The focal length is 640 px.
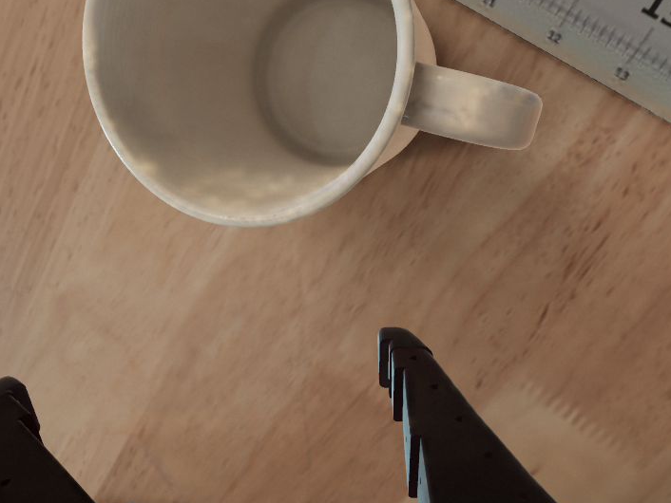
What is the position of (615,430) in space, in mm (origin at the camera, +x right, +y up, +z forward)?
(107, -68, 238)

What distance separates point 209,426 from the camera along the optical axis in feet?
0.95

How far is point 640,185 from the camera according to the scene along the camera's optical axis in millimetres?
220

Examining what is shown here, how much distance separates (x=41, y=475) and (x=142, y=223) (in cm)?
18.3

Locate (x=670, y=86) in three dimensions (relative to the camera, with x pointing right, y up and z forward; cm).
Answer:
(10.9, 5.4, 20.9)

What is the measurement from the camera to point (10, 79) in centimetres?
28.0

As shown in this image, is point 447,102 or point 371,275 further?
point 371,275

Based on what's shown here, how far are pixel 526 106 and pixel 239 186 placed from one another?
79 mm

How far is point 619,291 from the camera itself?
228 mm

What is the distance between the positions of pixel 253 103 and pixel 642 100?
13.4cm

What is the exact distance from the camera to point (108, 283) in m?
0.29

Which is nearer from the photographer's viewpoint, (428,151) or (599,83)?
(599,83)

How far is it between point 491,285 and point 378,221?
50 millimetres

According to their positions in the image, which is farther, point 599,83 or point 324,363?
point 324,363

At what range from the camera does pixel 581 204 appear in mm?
226

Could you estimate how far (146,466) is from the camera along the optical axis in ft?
0.99

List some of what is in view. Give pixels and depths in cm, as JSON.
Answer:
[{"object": "white mug", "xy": [310, 102], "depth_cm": 24.0}]

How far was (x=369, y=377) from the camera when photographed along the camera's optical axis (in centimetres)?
26.2
